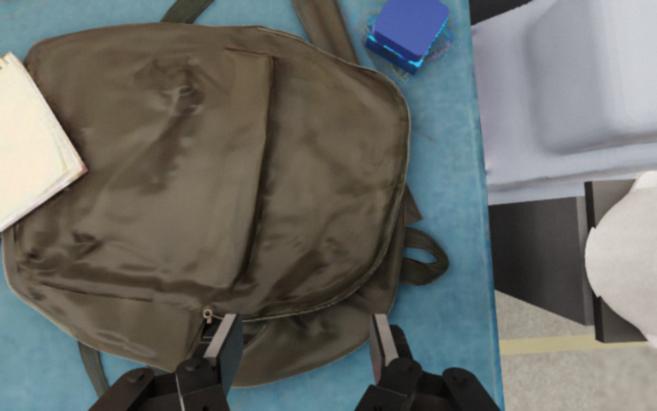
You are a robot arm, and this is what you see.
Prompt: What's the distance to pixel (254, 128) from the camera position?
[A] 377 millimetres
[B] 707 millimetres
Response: A

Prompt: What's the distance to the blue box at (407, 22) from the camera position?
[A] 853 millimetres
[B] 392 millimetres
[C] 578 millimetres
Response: B

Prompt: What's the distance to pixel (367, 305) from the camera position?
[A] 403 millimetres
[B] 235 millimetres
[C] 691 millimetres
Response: A

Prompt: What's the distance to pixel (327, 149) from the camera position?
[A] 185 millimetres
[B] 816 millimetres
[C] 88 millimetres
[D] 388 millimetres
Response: D

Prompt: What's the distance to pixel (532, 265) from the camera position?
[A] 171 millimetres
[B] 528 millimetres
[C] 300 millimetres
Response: B

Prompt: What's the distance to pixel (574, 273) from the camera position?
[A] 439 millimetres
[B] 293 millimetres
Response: A

